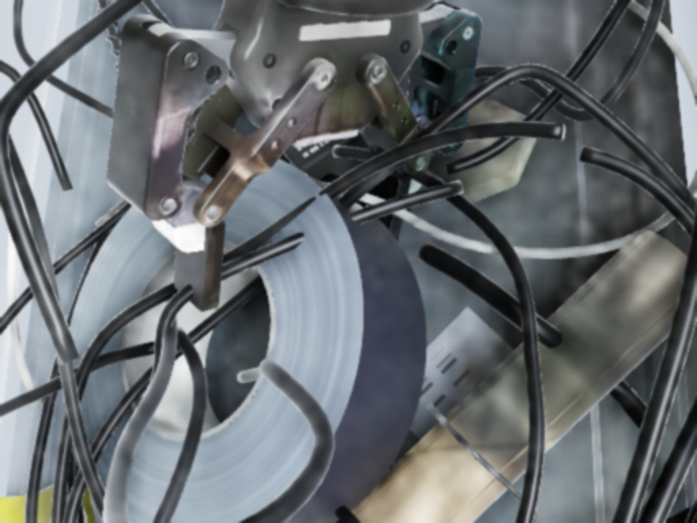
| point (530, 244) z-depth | 36.0 centimeters |
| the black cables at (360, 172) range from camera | 29.6 centimeters |
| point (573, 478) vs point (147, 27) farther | point (573, 478) |
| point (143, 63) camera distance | 24.1 centimeters |
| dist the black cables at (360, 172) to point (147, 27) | 9.1 centimeters |
